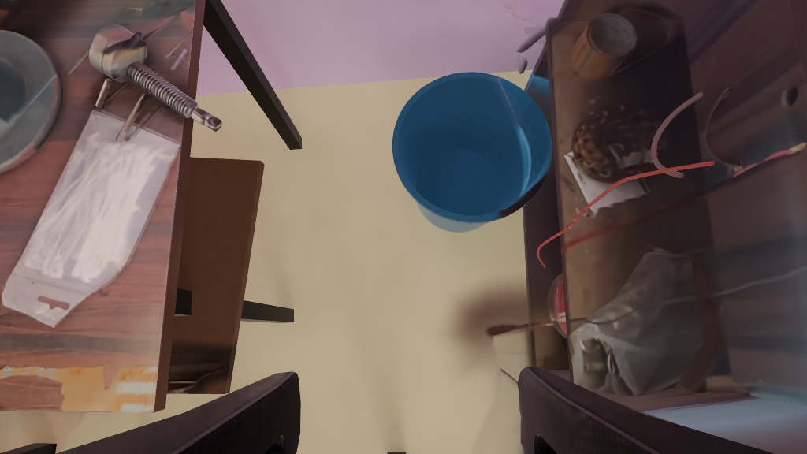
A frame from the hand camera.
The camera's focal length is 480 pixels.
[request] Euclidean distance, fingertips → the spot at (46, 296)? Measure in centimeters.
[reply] 43.5
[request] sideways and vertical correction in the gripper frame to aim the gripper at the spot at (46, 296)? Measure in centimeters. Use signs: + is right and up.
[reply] -30.9, -10.2
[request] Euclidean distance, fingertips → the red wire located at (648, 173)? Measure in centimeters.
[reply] 40.2
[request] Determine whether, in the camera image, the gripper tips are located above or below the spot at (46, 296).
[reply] below
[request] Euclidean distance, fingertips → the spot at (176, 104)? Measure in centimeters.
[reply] 41.1
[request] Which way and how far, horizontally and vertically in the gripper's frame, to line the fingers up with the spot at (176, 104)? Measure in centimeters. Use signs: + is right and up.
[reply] -20.5, 5.7
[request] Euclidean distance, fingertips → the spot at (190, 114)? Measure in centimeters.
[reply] 41.0
